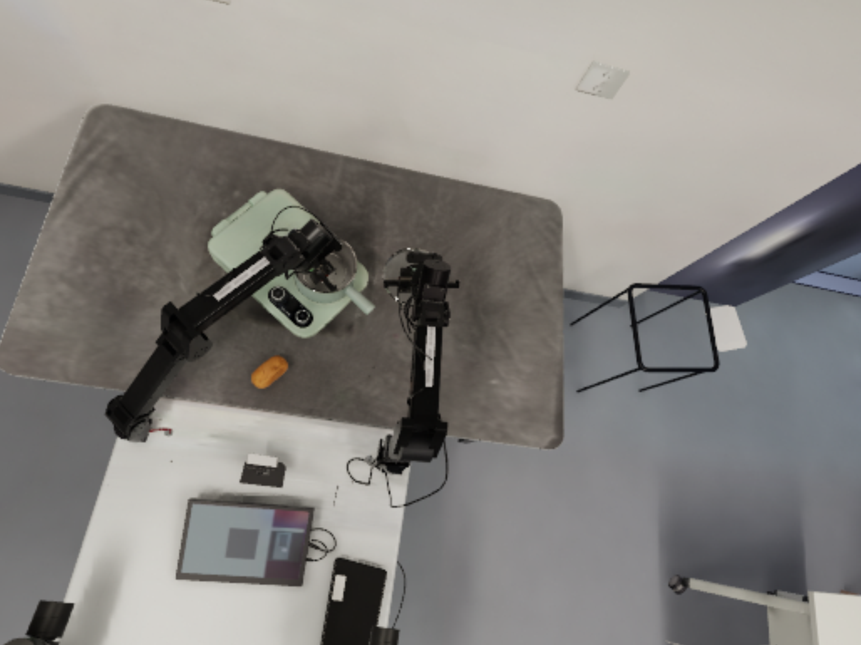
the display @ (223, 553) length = 0.3 m
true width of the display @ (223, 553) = 0.2 m
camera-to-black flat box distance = 1.3 m
